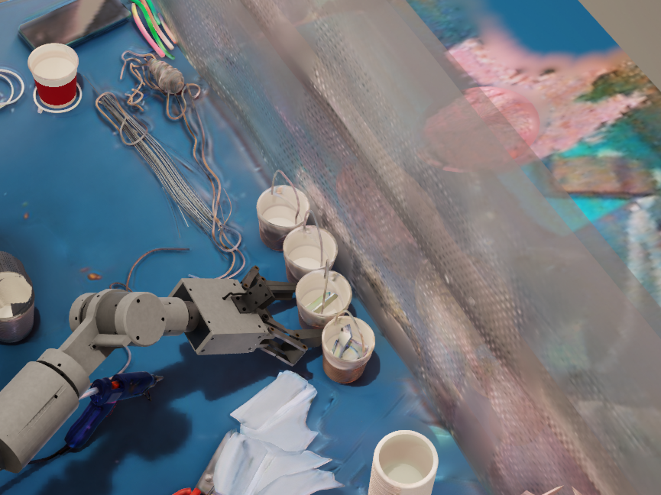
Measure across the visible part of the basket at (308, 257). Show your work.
Physical size ≈ 7.3 cm
Edge pixels: (283, 255), (331, 234)
Size in the image = sqrt((331 - 283)^2 + (255 - 234)^2) = 52 px
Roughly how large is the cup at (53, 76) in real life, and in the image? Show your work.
Physical size ≈ 9.4 cm
Edge pixels: (53, 43), (53, 107)
Size in the image = 107 - 43 = 64 px
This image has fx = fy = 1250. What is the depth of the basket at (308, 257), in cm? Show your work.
Depth = focal length * physical size / size in the image = 1250 * 7.3 / 52 = 175.5 cm
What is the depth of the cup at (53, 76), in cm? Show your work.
Depth = focal length * physical size / size in the image = 1250 * 9.4 / 64 = 183.6 cm
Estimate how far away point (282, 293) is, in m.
1.672
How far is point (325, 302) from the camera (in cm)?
167.7
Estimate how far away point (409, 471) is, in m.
1.471
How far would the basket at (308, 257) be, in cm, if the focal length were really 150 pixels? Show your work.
Depth = focal length * physical size / size in the image = 150 * 7.3 / 52 = 21.1 cm
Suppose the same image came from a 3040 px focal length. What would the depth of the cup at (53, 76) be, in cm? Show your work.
Depth = focal length * physical size / size in the image = 3040 * 9.4 / 64 = 446.5 cm
